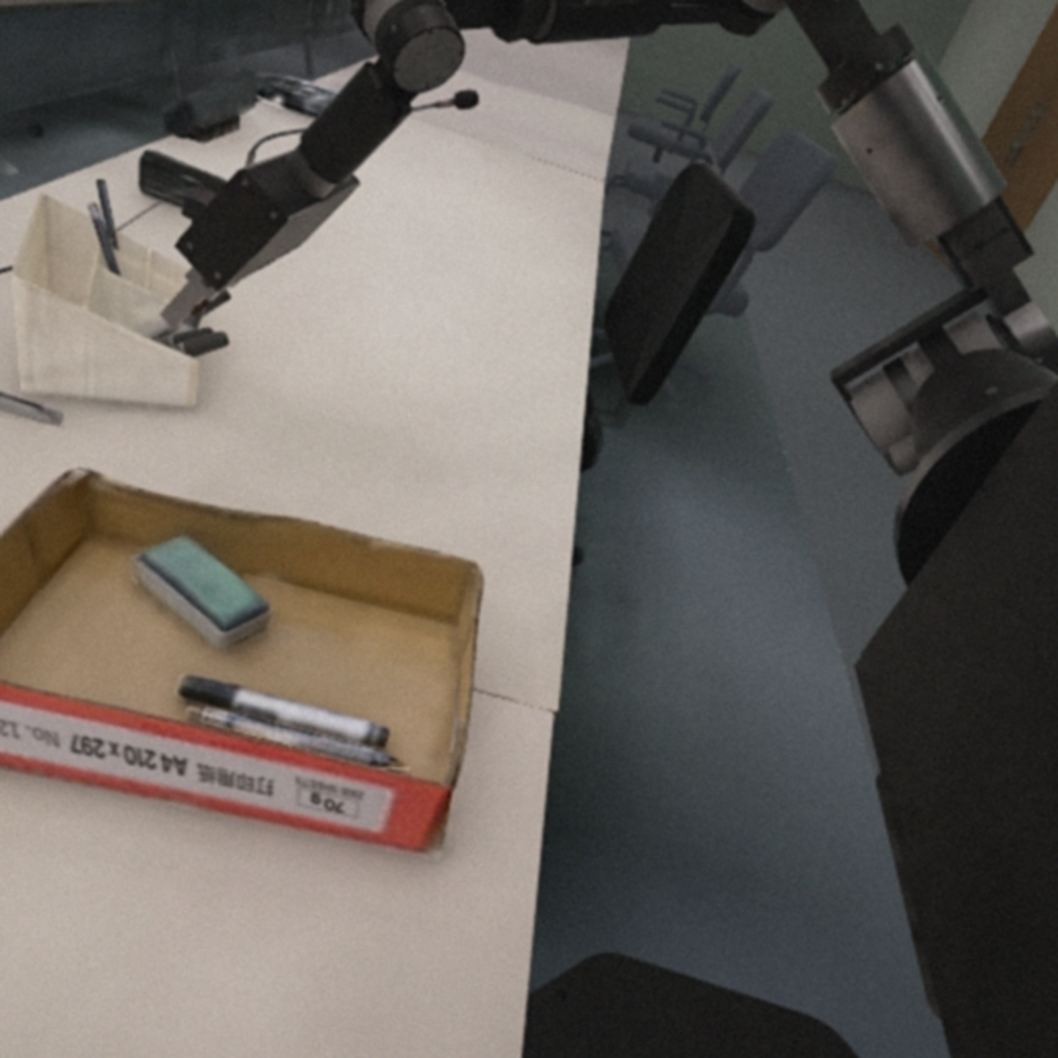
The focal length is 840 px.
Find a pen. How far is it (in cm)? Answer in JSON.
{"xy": [386, 762], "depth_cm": 58.3}
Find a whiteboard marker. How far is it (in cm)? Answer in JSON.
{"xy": [184, 689], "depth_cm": 57.8}
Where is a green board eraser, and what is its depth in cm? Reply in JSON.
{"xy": [199, 572], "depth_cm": 64.5}
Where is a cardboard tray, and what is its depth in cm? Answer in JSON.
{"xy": [89, 656], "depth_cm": 59.4}
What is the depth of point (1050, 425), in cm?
47.0
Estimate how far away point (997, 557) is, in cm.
47.8
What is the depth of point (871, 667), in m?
0.580
